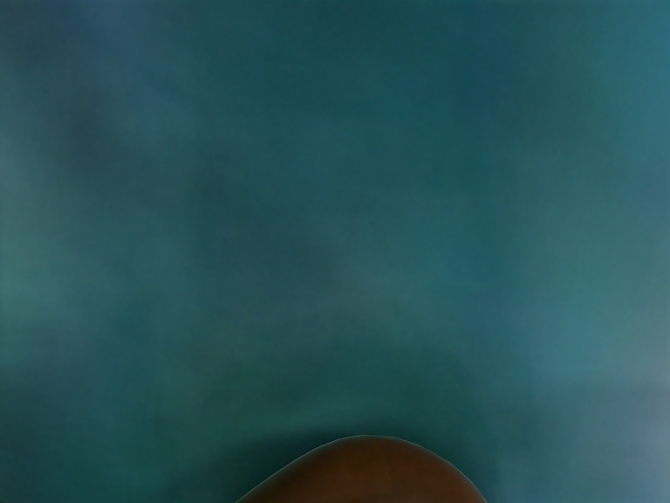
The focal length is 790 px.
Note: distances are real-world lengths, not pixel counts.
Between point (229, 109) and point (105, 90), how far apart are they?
1.2 cm

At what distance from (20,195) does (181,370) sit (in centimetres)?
2.7

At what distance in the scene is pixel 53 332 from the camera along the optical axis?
0.09 m

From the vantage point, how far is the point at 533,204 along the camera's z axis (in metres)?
0.08

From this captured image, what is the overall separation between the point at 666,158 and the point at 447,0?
0.091 feet

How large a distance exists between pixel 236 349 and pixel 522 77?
0.145 feet

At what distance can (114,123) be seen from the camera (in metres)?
0.08

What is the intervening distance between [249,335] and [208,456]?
0.066 feet

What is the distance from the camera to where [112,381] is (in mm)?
96

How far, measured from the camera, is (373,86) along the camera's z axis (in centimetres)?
7.7

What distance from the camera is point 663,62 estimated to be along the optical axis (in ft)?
0.24

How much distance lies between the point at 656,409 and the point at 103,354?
6.7cm

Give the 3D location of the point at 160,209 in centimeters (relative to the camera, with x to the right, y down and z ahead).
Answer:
(-1.8, -0.4, 8.4)

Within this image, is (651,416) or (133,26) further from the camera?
(651,416)

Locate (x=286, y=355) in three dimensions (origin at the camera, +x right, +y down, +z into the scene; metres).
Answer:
(-0.006, 0.012, 0.093)

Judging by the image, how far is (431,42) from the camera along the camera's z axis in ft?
0.24

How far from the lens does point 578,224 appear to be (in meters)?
0.08

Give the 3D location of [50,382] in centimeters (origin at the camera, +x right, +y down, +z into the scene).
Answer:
(-3.5, 1.6, 9.6)

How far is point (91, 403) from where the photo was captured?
0.10 meters
